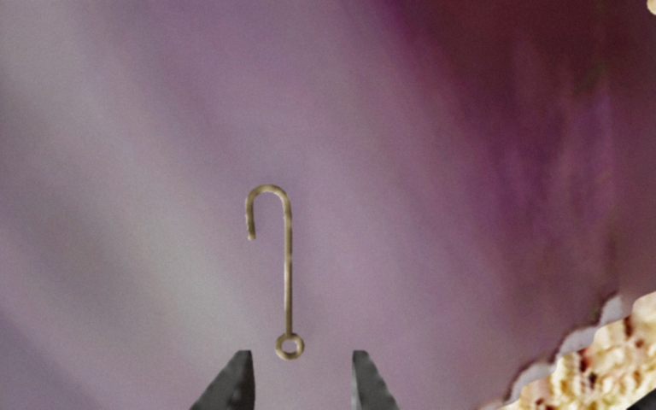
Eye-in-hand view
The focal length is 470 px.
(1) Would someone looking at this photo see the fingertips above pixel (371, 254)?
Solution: No.
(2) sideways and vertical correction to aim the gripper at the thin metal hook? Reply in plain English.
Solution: Shift it 0.2 inches left and 1.2 inches up.
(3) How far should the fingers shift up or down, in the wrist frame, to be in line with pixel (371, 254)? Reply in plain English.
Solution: Shift 0.5 inches up to line up.
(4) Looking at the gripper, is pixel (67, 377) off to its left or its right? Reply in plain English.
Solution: Left, no doubt.
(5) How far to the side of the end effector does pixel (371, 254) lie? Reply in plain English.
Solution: About 0.7 inches right.
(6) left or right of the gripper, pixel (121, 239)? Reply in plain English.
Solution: Left, judging by the image.
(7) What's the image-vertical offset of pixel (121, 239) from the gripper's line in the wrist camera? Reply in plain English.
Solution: 0.7 inches up relative to the gripper axis.
